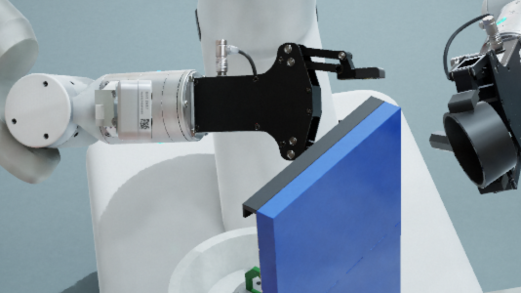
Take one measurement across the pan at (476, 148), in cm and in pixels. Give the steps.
Physical span ≈ 6.0 cm
Edge pixels: (445, 112), (510, 169)
Span in pixels = sqrt((510 - 445)^2 + (169 - 112)^2) = 86 px
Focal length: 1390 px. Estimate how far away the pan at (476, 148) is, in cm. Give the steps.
Depth = focal length * physical span / span in pixels = 1390 * 6.0 / 86 = 97.0 cm
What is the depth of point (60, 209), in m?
2.347
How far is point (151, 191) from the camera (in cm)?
192.7
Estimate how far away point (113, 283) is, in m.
1.782
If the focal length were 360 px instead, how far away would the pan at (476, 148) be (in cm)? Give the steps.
Depth = focal length * physical span / span in pixels = 360 * 6.0 / 86 = 25.1 cm
